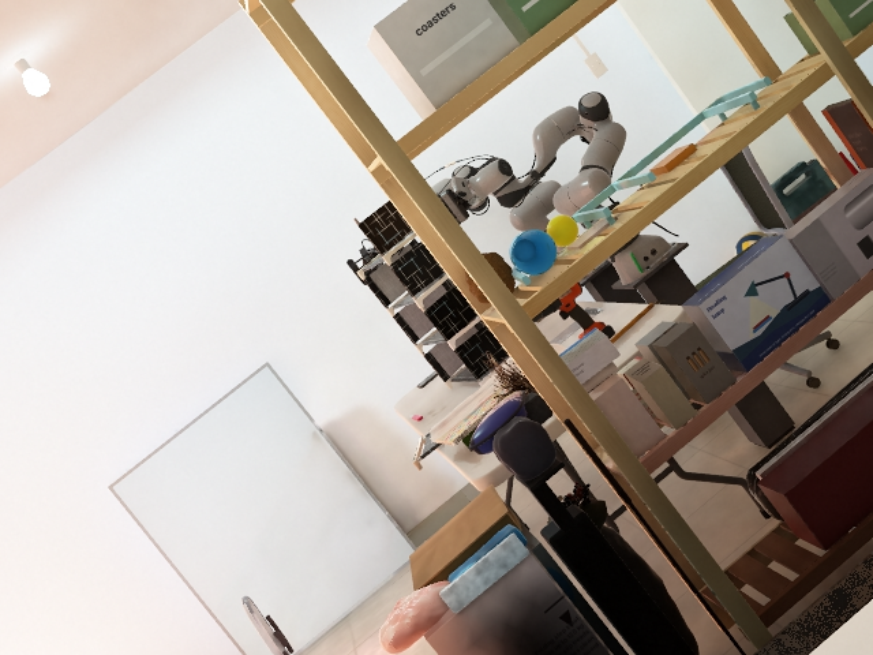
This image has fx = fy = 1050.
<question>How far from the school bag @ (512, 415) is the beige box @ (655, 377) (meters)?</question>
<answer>0.35</answer>
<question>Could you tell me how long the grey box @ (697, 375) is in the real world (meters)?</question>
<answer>0.19</answer>
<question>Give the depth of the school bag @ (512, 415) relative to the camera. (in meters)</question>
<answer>2.51</answer>
